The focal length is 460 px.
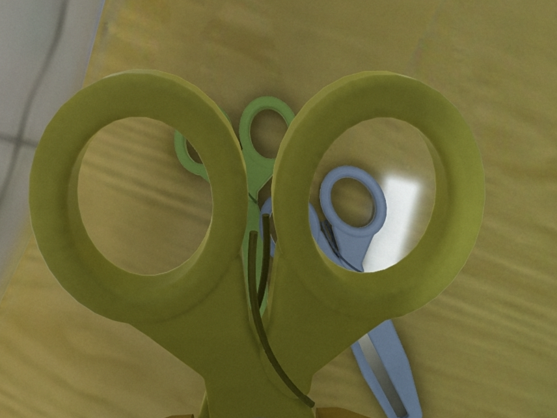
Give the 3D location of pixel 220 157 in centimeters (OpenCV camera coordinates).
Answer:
(-0.8, -0.7, 6.0)

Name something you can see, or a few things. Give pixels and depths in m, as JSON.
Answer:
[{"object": "yellow scissors", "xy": [269, 353], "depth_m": 0.073}]

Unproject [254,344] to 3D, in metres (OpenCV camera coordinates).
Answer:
(-0.004, 0.021, 0.072)

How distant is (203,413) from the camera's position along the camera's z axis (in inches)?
3.23

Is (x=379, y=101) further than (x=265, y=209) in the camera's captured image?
No

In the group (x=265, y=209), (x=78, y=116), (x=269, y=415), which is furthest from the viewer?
(x=265, y=209)

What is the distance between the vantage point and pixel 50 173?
5.9 cm

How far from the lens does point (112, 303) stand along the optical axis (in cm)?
6.7

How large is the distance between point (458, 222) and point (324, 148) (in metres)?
0.02

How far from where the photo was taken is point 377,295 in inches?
2.78

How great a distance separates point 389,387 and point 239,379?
170mm

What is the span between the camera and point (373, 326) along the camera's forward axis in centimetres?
7.3

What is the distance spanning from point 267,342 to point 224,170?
0.094 feet

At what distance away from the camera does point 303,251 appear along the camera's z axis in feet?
0.22

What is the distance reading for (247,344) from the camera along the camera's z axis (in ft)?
0.24

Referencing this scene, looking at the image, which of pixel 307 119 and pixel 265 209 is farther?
pixel 265 209

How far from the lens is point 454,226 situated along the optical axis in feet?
0.22
